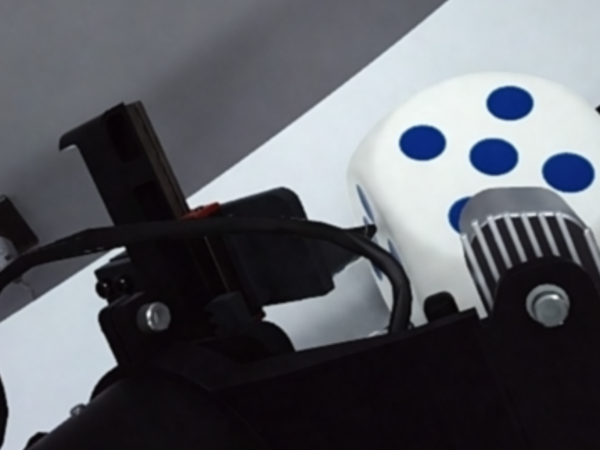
Which sits closer to the camera, the spot at (68, 244) or the spot at (542, 317), in this frame?
Answer: the spot at (542, 317)
How far into the scene is the spot at (200, 122), counting from the camera, in cm?
Answer: 84.4 cm
The spot at (464, 222) is how far from the camera, in cm?
Answer: 13.6 cm
Looking at this photo, what's the depth of the spot at (117, 202), in cm?
Answer: 17.2 cm
What's the distance to the spot at (176, 32) from the camera position, in cm?
Answer: 73.3 cm
Along the viewing direction, how far away is the spot at (7, 115), in cm?
Answer: 67.0 cm
